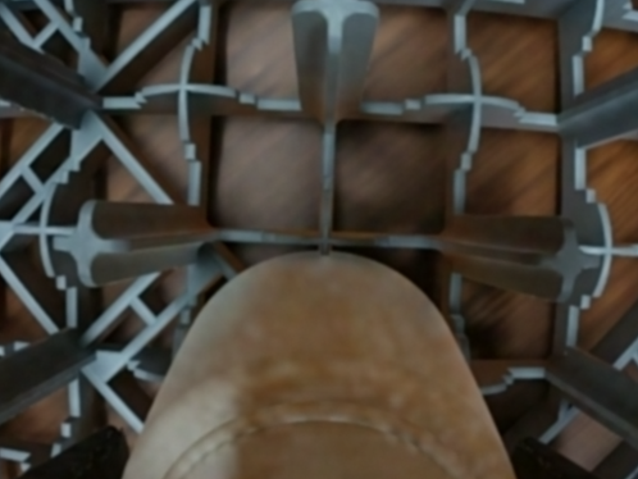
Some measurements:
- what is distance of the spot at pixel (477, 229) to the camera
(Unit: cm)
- 13.5 cm
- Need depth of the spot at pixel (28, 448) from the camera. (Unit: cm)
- 16.8 cm
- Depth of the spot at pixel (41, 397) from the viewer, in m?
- 0.139 m
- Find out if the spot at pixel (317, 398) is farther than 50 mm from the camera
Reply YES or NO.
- YES
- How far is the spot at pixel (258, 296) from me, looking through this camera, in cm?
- 10.9 cm
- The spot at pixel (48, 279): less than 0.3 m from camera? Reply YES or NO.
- YES
